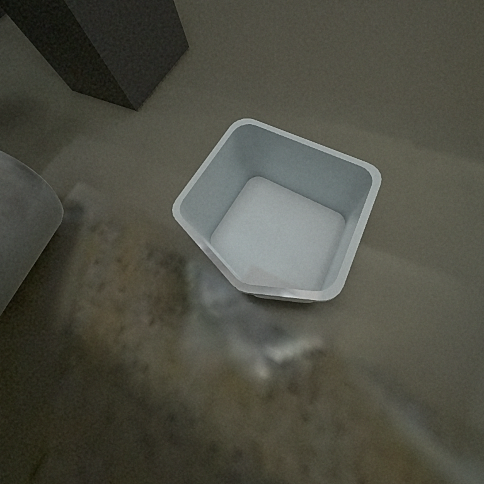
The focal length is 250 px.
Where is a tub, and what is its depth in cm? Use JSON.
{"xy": [252, 208], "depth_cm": 26.4}
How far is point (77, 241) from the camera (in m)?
0.291
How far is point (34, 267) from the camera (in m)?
0.287
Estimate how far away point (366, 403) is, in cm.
19.0
